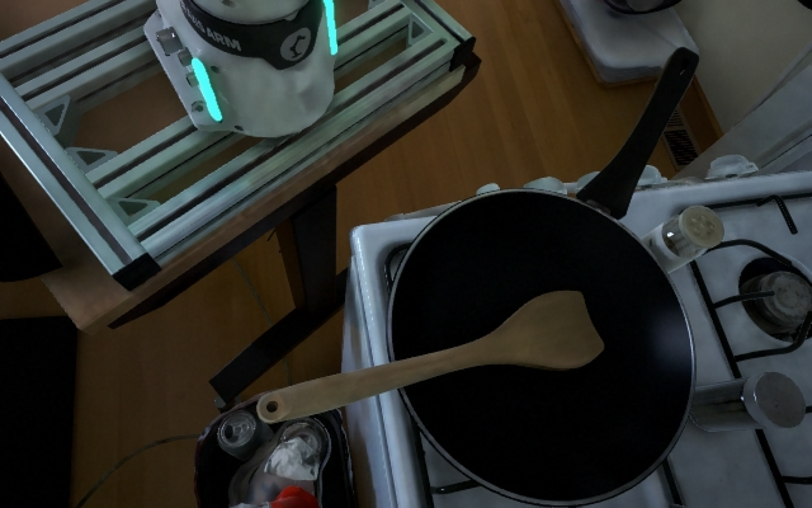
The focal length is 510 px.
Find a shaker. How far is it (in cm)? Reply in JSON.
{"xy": [707, 405], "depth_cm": 46.7}
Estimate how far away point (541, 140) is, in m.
1.754
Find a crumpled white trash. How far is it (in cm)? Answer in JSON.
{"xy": [291, 464], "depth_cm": 61.4}
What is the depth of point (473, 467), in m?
0.387
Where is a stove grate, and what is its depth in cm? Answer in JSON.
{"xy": [424, 475], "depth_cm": 44.2}
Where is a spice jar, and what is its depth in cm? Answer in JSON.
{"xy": [679, 240], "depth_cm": 45.5}
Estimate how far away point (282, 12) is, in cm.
42.1
